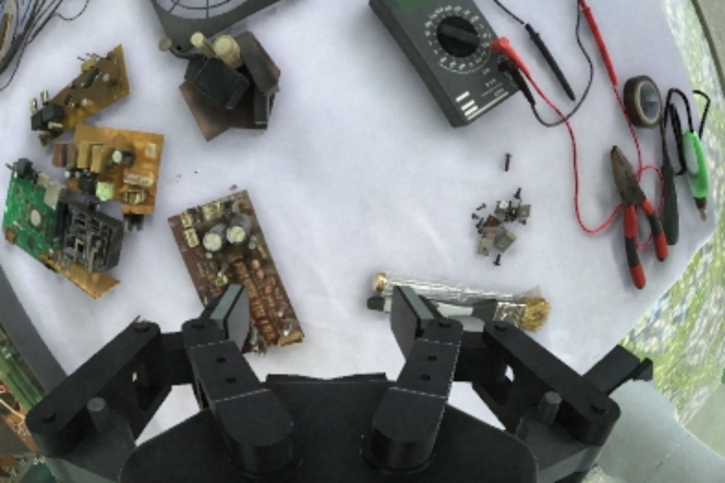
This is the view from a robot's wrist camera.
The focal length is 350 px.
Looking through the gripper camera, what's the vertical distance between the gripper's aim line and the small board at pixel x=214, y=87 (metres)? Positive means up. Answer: 0.118
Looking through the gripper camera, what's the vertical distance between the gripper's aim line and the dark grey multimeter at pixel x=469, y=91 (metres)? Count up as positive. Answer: 0.120
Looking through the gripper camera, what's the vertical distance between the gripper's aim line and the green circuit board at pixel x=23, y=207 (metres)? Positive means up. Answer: 0.026
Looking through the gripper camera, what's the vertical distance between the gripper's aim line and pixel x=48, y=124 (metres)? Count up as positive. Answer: 0.106
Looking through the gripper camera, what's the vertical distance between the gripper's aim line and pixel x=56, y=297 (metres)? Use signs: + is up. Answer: -0.076
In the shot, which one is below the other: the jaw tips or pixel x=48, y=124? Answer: the jaw tips
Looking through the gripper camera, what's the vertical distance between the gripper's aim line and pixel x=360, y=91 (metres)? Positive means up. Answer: 0.120
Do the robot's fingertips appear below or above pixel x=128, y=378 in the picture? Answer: above
